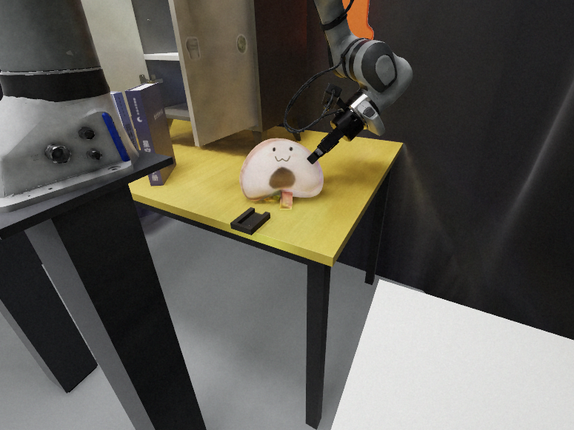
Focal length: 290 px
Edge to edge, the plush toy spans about 21.2 cm.
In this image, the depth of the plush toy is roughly 71.8 cm.
